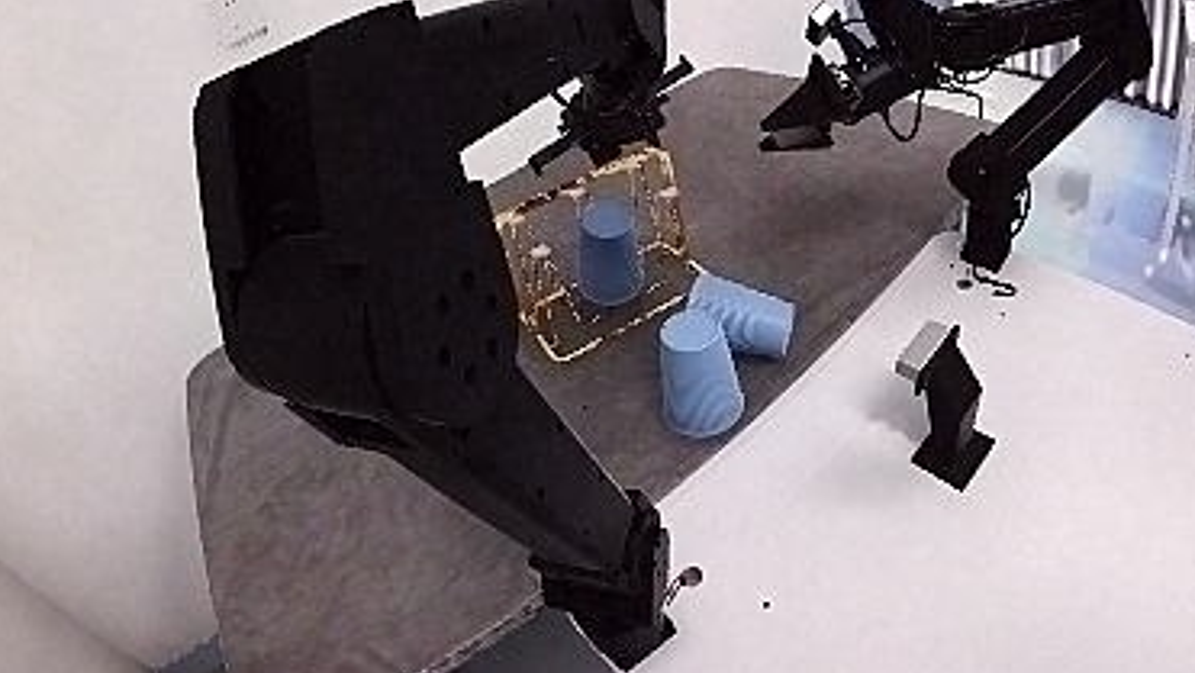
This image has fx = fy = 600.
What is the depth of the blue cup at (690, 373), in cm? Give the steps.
Physical size ~ 6.6 cm
Edges: (663, 375), (733, 370)
Size in the image = sqrt((733 - 663)**2 + (375 - 370)**2) = 70 px
Depth = focal length * physical size / size in the image = 600 * 6.6 / 70 = 56.6 cm
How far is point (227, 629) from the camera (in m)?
0.49
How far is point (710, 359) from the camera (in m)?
0.51
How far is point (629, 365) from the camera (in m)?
0.67
